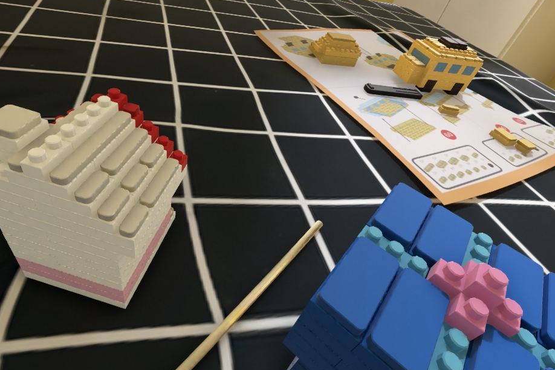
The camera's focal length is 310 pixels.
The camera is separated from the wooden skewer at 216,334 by 7.7 cm.
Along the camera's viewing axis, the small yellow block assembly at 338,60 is 22.7 cm out.
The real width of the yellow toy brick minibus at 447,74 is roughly 4.9 cm.
